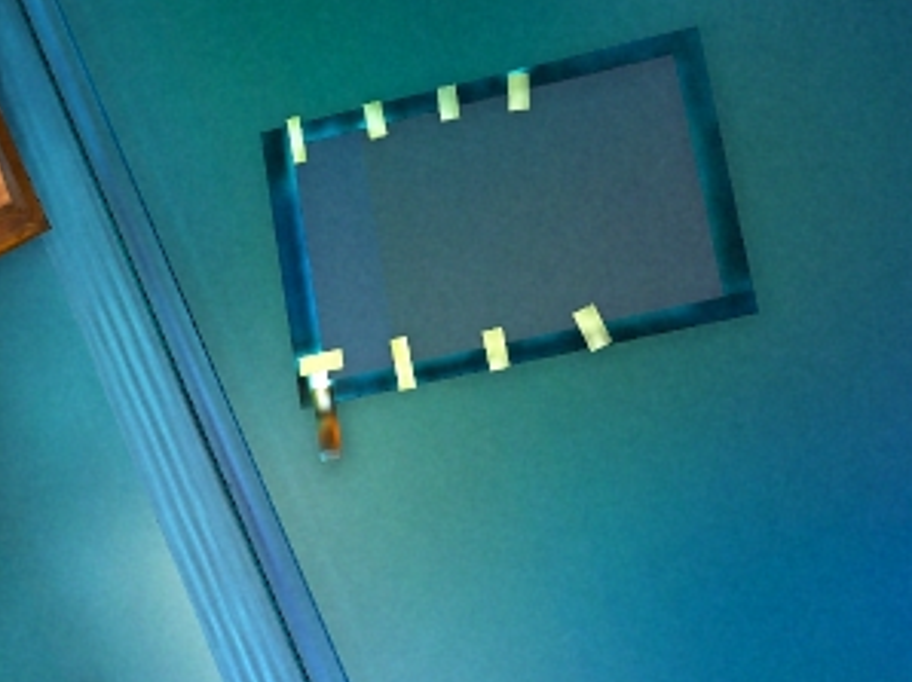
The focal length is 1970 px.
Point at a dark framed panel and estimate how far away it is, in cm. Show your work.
Position in the image: (396, 215)
Edges: (285, 295), (734, 193)
Size in pixels = √((734 - 285)² + (295 - 193)²) = 460 px
True size ≈ 21.6 cm
Distance from the camera = focal length × true size / size in pixels = 1970 × 21.6 / 460 = 92.5 cm
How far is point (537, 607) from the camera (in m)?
0.890
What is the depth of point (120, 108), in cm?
99.9
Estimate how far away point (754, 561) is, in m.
0.869
